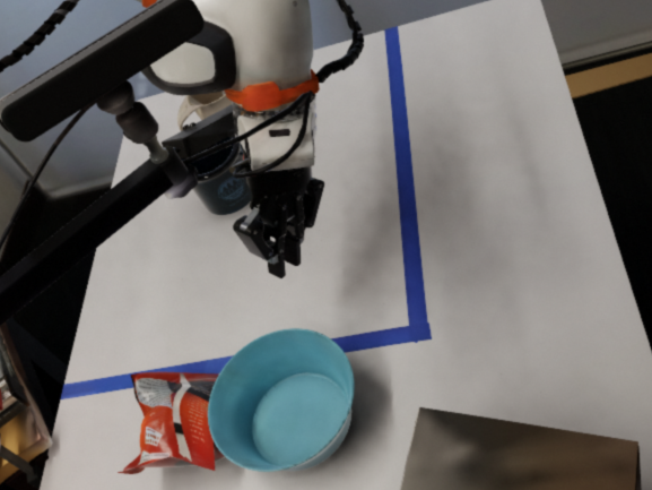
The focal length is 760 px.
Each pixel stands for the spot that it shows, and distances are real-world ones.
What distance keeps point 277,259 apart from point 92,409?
0.354 meters

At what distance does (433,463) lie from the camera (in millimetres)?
680

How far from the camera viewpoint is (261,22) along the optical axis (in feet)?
2.333

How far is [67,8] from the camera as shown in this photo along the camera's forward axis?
0.766 m

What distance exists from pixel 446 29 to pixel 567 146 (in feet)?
1.143

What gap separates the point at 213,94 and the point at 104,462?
1.996ft

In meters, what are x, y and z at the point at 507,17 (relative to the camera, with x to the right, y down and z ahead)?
(0.295, -0.369, 1.241)

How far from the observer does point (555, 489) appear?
0.643 meters

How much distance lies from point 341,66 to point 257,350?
0.356m

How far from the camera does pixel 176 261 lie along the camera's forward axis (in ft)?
3.761

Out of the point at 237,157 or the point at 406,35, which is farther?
the point at 406,35

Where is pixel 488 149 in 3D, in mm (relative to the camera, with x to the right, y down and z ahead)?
(229, -134, 1080)

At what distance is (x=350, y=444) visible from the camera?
87.6 centimetres

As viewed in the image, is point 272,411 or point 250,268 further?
point 250,268

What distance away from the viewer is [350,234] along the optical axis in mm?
1067

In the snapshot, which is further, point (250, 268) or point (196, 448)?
point (250, 268)

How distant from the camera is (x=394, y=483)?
831mm
